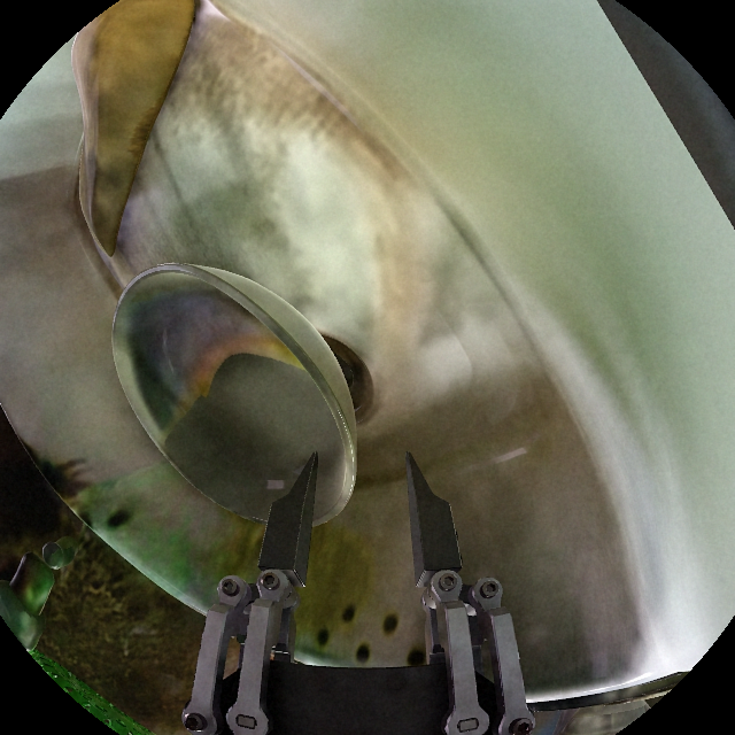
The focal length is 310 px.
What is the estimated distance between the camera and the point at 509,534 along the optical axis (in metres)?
0.130

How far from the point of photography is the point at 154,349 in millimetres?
177

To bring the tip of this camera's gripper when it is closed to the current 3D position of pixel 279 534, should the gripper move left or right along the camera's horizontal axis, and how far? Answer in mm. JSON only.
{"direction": "left", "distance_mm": 27}

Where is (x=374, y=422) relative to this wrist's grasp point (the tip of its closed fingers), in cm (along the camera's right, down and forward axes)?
(0.8, -0.3, 6.7)

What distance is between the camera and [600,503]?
0.092 metres

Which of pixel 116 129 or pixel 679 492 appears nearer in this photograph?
pixel 679 492

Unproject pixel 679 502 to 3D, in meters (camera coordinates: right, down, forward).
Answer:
(0.042, 0.018, 0.023)

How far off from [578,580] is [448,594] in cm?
7.0

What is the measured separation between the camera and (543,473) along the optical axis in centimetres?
14.1

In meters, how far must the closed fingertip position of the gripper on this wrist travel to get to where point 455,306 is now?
0.085

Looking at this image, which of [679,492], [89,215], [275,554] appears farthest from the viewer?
[89,215]

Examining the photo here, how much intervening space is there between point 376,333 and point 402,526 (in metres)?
0.127

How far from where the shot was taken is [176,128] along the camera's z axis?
0.122m

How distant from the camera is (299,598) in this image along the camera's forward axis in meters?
0.084

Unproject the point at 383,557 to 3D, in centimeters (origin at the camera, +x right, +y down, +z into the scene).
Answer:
(1.0, 12.2, 17.1)

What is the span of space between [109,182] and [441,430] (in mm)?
288

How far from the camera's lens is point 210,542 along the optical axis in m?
0.204

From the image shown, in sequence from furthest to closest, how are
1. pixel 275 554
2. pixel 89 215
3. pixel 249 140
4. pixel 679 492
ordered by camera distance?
pixel 89 215 → pixel 249 140 → pixel 275 554 → pixel 679 492

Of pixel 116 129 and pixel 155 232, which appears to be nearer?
pixel 116 129

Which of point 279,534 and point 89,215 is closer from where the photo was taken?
point 279,534

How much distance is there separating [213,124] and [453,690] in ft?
0.833

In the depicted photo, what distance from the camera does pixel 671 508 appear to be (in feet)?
0.088

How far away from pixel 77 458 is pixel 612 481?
1.031 feet

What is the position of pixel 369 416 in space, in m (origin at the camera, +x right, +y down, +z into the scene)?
(0.001, 0.032, 0.202)

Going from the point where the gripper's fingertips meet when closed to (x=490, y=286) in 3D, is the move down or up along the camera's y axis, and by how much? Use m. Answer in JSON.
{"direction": "up", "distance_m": 0.078}

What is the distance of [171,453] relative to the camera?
0.192 metres

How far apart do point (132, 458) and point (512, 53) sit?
28.2 cm
